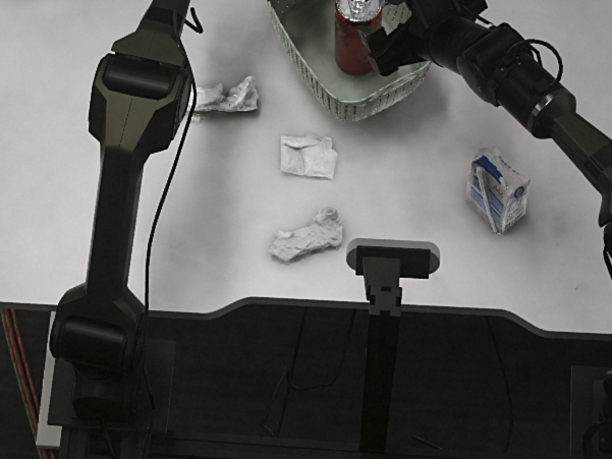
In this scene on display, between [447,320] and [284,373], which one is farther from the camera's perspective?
[447,320]

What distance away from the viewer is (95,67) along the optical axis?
2.358 metres

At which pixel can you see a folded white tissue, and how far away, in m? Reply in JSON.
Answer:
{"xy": [302, 160], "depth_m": 2.298}

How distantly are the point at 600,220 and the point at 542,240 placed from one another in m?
0.462

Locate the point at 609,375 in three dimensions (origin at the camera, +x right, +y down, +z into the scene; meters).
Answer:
(0.328, 0.157, 2.008)

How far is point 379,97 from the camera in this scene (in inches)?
87.18

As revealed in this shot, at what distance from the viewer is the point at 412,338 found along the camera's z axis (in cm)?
300.2

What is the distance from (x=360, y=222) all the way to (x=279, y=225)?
10.0 cm

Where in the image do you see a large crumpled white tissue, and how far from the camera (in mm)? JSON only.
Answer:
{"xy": [325, 235], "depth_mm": 2252}

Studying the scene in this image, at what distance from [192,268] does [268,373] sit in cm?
75.6

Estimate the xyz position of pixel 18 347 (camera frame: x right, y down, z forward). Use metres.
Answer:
(-0.469, 0.193, 3.000)

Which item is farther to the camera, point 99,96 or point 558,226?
point 558,226

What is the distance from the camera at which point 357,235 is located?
226.7 cm

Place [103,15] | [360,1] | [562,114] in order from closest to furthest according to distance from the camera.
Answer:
[562,114] → [360,1] → [103,15]

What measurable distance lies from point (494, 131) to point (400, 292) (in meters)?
0.626

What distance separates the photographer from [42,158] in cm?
231.0

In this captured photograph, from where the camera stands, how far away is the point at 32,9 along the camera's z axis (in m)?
2.391

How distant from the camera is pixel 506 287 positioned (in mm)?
2239

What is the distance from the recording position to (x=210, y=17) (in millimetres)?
2384
